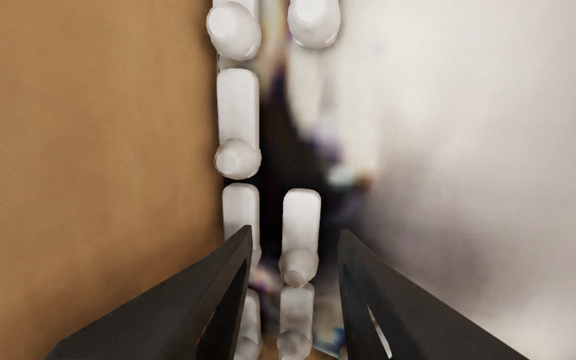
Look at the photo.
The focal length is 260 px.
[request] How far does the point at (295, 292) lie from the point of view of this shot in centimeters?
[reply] About 13.0 centimeters
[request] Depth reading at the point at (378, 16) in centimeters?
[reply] About 10.3 centimeters
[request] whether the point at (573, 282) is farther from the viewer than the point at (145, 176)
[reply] Yep
